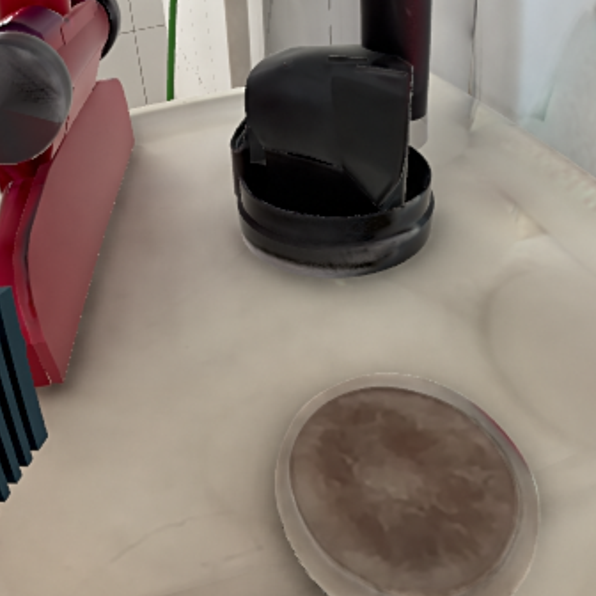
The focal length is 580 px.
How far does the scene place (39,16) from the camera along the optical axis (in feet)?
0.690

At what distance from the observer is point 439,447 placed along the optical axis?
0.604 feet

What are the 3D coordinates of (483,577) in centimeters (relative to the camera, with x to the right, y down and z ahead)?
(5.4, 7.9, 14.8)

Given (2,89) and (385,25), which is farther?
(385,25)

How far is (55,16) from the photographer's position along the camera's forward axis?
0.721 feet

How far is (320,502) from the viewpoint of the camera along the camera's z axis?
17.0 cm

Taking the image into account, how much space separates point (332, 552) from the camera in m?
0.157

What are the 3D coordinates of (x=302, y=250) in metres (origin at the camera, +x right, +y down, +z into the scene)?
(0.002, -0.022, 0.268)

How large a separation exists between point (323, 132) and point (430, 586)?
19.0 cm

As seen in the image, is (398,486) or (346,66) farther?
(346,66)

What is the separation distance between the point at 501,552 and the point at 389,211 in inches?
6.19

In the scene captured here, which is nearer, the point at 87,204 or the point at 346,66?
the point at 346,66

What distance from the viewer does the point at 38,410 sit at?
0.078 metres

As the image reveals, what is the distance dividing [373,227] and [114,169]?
0.582ft

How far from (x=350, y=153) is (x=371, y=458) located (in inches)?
5.40

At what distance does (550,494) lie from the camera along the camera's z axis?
17.9 cm

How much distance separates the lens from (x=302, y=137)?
0.258m
